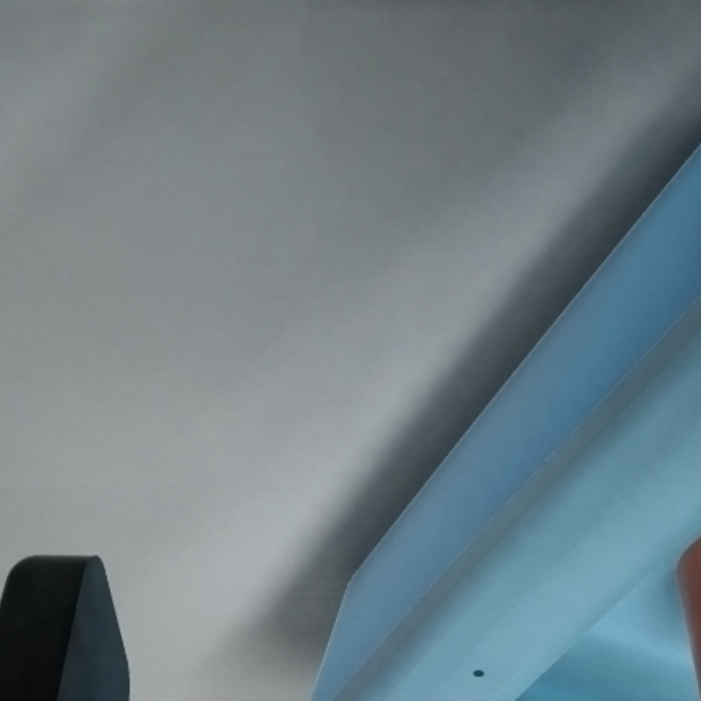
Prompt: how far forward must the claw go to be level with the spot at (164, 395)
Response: 0.190 m

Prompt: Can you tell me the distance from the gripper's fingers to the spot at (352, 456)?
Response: 0.270 m

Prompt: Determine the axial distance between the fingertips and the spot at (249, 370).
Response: 0.190 m

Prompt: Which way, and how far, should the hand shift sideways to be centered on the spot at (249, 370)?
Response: 0.047 m left

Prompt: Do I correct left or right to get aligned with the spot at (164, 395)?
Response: left

